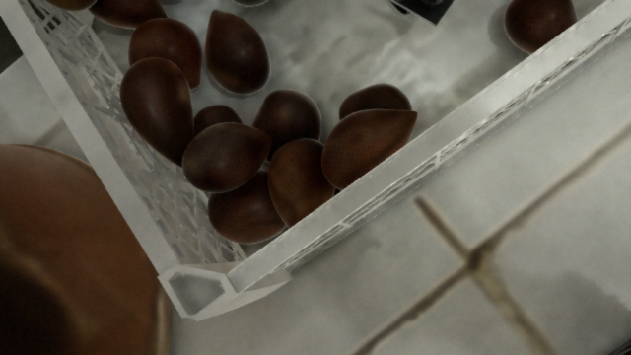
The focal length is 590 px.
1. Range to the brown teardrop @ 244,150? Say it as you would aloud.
Thirty-nine centimetres
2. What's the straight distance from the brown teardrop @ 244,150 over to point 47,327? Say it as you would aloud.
Sixteen centimetres
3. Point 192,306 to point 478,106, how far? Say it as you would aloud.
Eighteen centimetres
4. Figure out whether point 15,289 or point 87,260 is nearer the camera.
Point 15,289
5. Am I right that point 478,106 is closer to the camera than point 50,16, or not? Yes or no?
Yes
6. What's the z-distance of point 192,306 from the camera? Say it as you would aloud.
Thirty-two centimetres
